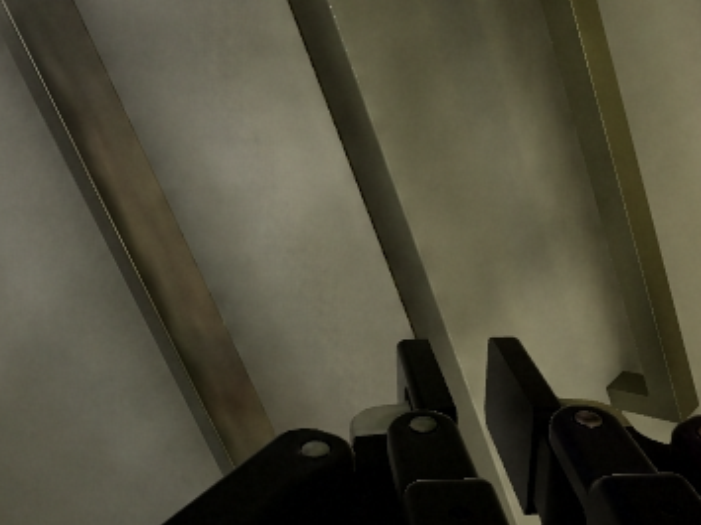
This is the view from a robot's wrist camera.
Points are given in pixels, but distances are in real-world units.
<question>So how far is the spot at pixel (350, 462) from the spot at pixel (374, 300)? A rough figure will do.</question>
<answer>Approximately 12 cm</answer>
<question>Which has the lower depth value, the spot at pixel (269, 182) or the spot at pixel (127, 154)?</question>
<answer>The spot at pixel (127, 154)</answer>
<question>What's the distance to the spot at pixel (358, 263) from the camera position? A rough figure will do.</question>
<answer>Approximately 23 cm</answer>
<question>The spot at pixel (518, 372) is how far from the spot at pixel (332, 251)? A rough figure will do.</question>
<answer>Approximately 9 cm</answer>
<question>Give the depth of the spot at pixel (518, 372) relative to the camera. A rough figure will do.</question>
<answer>Approximately 15 cm</answer>
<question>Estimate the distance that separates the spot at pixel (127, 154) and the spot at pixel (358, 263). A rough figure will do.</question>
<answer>Approximately 9 cm</answer>
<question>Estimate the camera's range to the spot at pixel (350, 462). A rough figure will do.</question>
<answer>Approximately 12 cm</answer>
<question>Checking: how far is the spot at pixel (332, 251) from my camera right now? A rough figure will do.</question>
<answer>Approximately 23 cm</answer>
